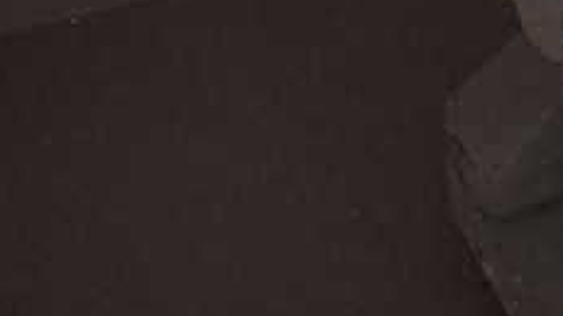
Measured from the camera, point x=559, y=77 is 290 centimeters away.
Point x=559, y=77 lies at a distance from point x=503, y=55 of about 14 centimeters.
In this image, the depth of point x=529, y=248 is roughly 294 centimeters.
Point x=551, y=138 lies at roughly 291 centimeters from the camera.
Looking through the camera, point x=525, y=184 is about 295 centimeters away.
Between point x=507, y=246 and point x=512, y=202, the distance is 8 centimeters.
In camera coordinates, point x=507, y=246 has a depth of 295 centimeters.
